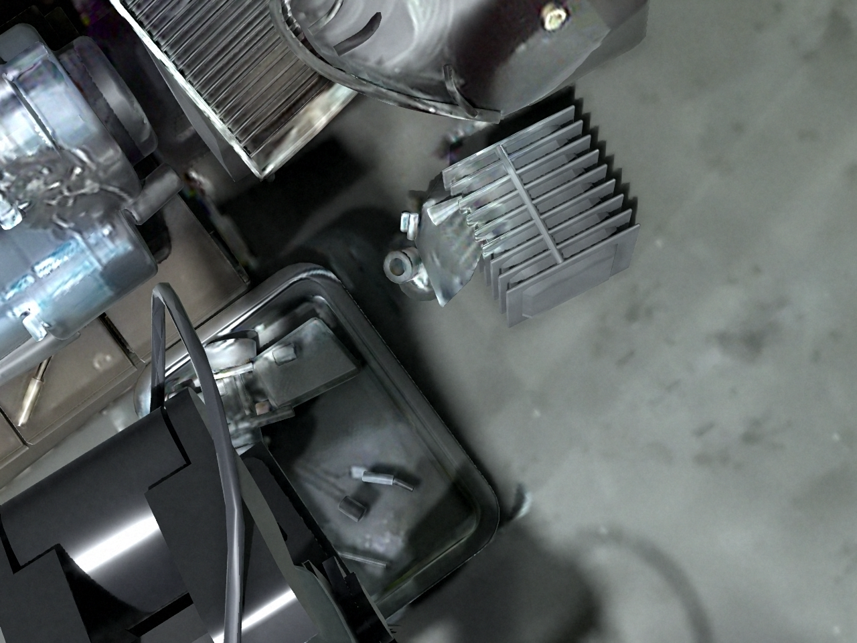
What's the actual width of the finned cylinder barrel (meters)? Answer: 0.19
From the camera, how far is the finned cylinder barrel (meters)? Answer: 1.25
